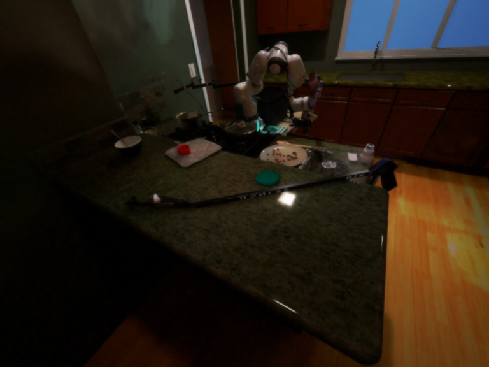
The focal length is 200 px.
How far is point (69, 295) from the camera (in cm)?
102.1
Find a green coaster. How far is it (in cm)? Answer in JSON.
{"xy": [271, 179], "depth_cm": 69.9}
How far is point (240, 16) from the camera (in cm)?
236.2
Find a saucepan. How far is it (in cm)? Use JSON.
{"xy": [186, 123], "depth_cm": 137.2}
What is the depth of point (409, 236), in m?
1.676
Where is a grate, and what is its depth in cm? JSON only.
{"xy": [223, 145], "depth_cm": 118.6}
